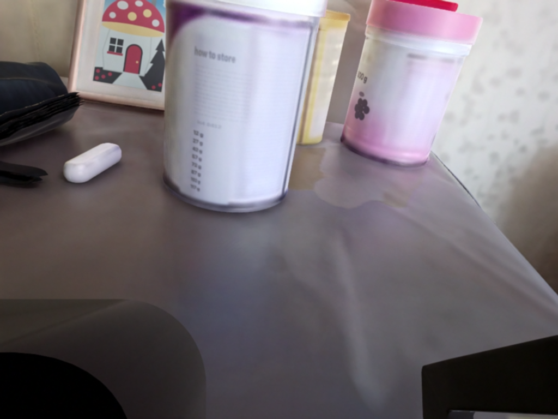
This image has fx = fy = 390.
Input: Is the pink lidded tub at <393, 85> nearer the camera than the surface at <414, 211> is?
Output: No.
Input: Which is the far one, the surface at <133, 86> or the white small case at <92, 160>?
Output: The surface at <133, 86>.
Input: Is the distance from the camera to the surface at <365, 225> greater than the distance to the surface at <119, 339>?
Output: Yes.
Input: Guess how far the surface at <80, 323> is from the lens.
Output: Around 1.9 centimeters.
